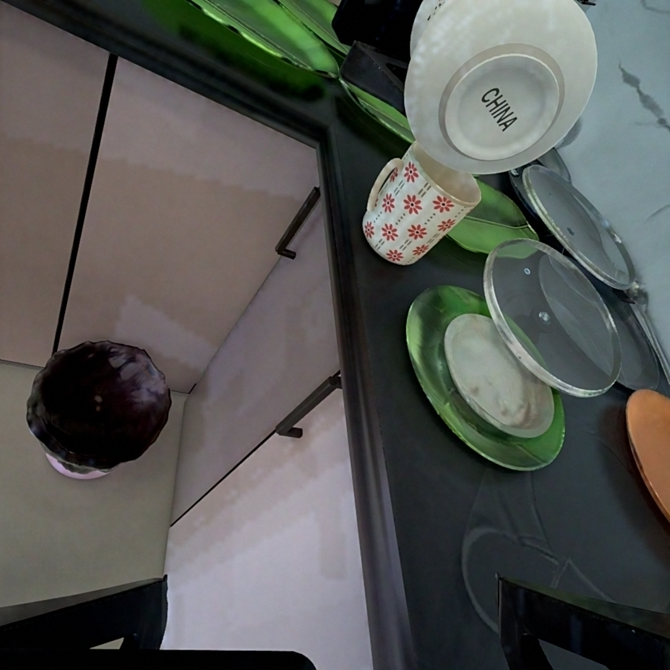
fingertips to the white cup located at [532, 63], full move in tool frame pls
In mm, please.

72mm to the right, 174mm up, 33mm forward

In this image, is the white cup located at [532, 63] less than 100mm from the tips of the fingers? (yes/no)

no

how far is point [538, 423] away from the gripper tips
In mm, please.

347mm

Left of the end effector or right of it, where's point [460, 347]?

right

